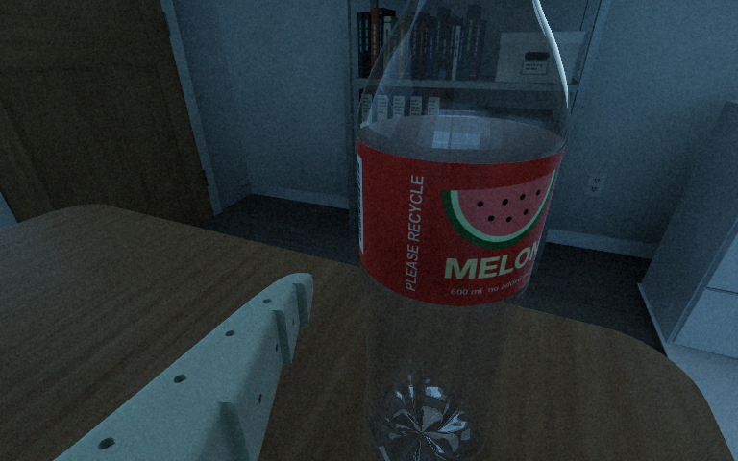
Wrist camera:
EE-frame vertical error the clear bottle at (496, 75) (centimetres) = up by 4.5
end effector approach offset of the clear bottle (centimetres) = 1.6
the spot at (594, 343) left or right of hand = right
lateral correction for the clear bottle = right
end effector line-up move for the spot at (356, 370) (centimetres) = left by 1.1; down by 14.2
